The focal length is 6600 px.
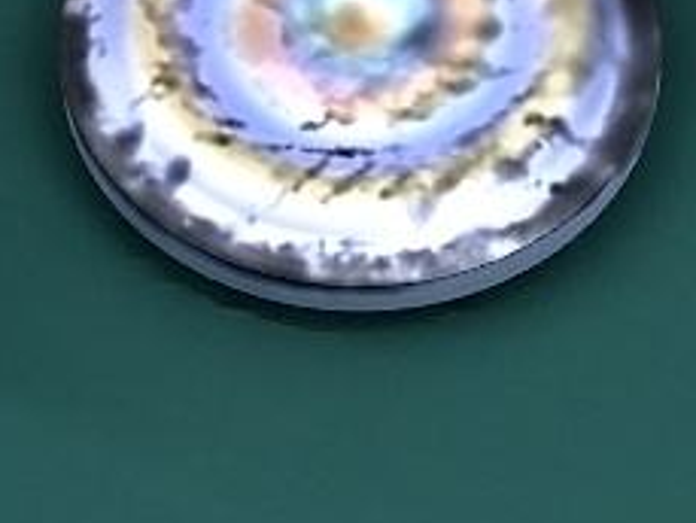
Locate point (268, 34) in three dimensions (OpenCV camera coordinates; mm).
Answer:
(-6, -18, 515)

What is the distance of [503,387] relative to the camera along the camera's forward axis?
507 millimetres

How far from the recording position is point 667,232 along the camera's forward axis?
1.688 feet

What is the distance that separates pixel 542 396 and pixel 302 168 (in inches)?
1.00

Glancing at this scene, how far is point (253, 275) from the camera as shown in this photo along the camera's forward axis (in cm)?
50.6

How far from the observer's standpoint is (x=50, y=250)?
51.4cm

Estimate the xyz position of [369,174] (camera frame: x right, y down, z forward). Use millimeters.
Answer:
(2, -7, 508)

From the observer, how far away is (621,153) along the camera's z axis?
0.511m

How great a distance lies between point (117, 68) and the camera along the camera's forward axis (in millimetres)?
514

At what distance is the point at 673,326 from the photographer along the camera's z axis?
0.510 meters

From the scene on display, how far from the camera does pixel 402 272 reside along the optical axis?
505mm
